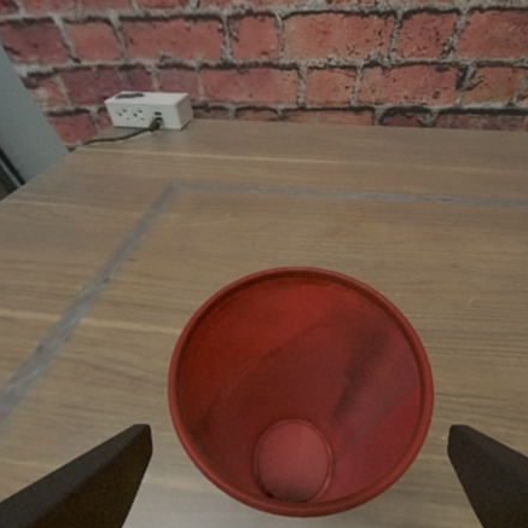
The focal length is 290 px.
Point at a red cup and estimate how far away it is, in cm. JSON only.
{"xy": [243, 396], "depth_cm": 14.8}
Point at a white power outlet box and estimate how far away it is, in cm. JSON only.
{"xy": [151, 120], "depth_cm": 54.8}
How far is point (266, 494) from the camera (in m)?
0.174
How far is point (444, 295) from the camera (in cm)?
27.9
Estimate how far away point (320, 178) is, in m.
0.434
